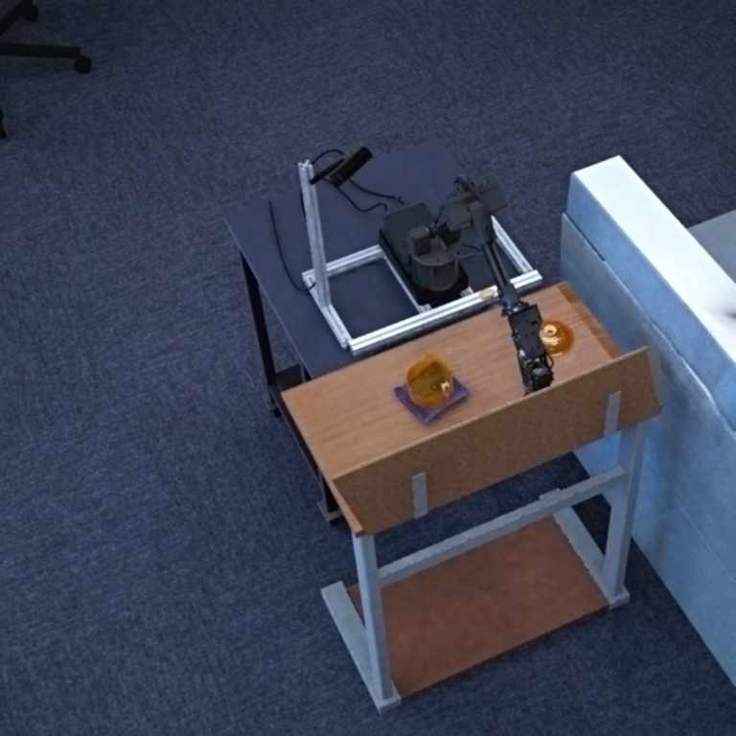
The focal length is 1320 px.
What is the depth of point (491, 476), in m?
2.278
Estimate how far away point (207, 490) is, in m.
3.173
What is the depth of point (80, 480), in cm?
321.8
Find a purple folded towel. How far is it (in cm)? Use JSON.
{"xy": [425, 413], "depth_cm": 236.6}
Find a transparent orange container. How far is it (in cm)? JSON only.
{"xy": [433, 373], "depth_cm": 241.4}
